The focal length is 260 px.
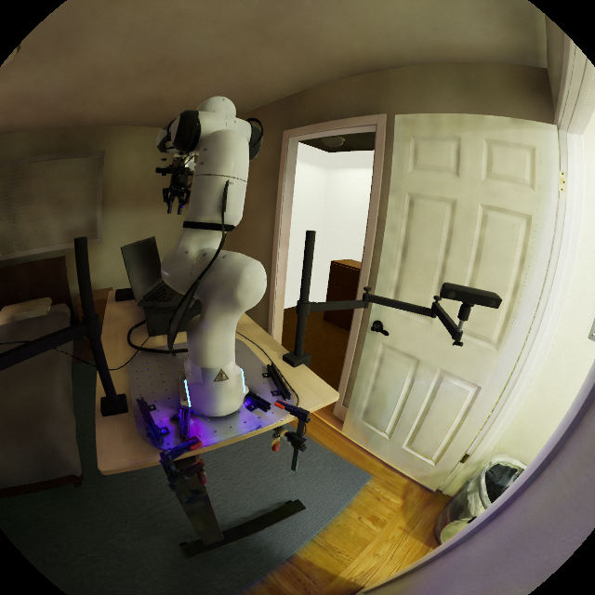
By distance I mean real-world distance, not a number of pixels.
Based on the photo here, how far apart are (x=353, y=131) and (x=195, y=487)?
1967 millimetres

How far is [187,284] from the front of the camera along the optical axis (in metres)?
0.47

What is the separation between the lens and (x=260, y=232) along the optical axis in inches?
85.75

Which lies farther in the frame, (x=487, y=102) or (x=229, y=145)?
(x=487, y=102)

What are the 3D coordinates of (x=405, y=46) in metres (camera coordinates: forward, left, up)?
(0.794, -0.551, 1.275)

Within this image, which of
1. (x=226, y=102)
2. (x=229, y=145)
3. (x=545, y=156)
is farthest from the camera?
(x=545, y=156)

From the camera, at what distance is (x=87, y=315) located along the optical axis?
16.38 inches

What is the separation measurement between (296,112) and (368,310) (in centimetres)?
156.5

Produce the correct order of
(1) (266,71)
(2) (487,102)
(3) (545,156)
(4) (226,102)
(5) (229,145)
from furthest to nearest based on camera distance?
1. (1) (266,71)
2. (2) (487,102)
3. (3) (545,156)
4. (4) (226,102)
5. (5) (229,145)

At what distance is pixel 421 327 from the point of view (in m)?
1.16

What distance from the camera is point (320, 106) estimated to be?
4.850 feet

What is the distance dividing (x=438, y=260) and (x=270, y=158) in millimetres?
1586

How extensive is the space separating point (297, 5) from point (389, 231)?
1206mm

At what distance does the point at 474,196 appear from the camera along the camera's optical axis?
2.839 feet

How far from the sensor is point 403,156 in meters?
1.06

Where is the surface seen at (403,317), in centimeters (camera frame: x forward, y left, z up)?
(122.9, -53.6, -10.1)

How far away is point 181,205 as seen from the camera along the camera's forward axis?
0.91 meters

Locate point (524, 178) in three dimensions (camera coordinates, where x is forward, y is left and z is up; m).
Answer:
(0.679, -0.913, 0.476)

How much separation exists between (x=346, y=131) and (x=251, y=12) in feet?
3.21

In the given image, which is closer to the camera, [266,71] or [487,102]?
[487,102]

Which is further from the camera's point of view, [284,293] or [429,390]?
[284,293]

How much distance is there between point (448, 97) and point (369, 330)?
1.37 metres

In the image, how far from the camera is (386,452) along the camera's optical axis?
1402 millimetres
